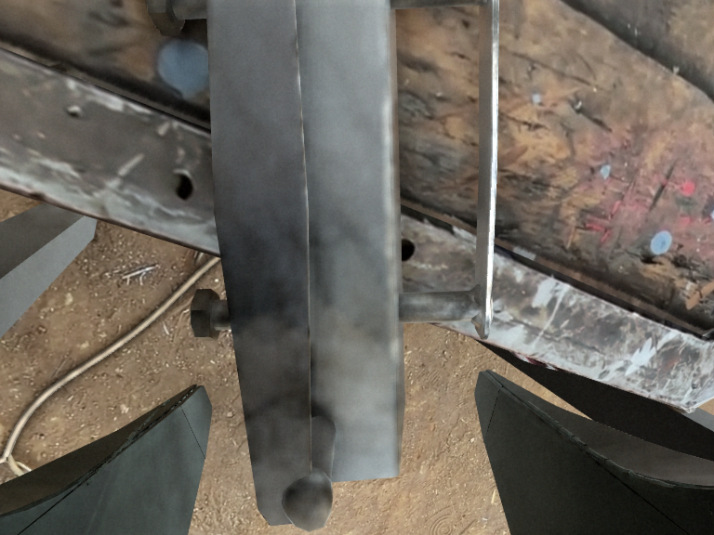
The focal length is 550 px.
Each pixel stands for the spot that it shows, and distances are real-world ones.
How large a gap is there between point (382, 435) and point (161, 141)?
94 mm

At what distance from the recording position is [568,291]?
0.617ft

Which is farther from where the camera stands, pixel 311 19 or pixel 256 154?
pixel 311 19

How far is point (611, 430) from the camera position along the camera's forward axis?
9.3 cm

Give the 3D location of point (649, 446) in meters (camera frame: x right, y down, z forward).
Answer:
(0.046, 0.028, 0.085)

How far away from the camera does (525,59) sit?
0.17 metres

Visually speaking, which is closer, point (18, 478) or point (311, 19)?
point (18, 478)

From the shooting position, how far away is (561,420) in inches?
3.92

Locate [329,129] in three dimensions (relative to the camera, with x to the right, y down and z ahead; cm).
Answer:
(-0.6, -3.0, 11.7)

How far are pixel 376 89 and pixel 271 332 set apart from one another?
0.183ft

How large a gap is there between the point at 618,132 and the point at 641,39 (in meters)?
0.03

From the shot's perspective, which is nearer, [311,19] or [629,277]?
[311,19]

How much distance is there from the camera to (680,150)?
191 mm

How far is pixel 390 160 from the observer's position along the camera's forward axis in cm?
12.0

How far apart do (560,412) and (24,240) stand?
51.0 cm

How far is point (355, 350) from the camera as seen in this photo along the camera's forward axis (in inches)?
5.14

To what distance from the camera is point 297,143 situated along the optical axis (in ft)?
0.29
